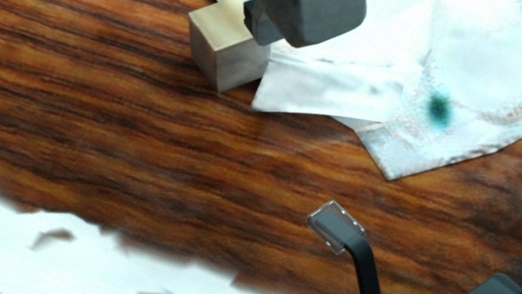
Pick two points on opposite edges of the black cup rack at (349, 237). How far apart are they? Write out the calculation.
Real size ≈ 4.0 cm
Edges: (321, 206), (381, 293)
Apparent size = √((381 - 321)² + (293 - 206)²) = 106 px
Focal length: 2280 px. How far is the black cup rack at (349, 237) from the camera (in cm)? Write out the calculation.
Distance from the camera = focal length · real size / apparent size = 2280 · 4.0 / 106 = 86.0 cm
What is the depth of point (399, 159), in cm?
106.4
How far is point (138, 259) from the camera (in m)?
1.030
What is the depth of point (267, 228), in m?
1.041
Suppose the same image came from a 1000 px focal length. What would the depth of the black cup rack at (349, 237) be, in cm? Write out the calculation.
Distance from the camera = focal length · real size / apparent size = 1000 · 4.0 / 106 = 37.7 cm
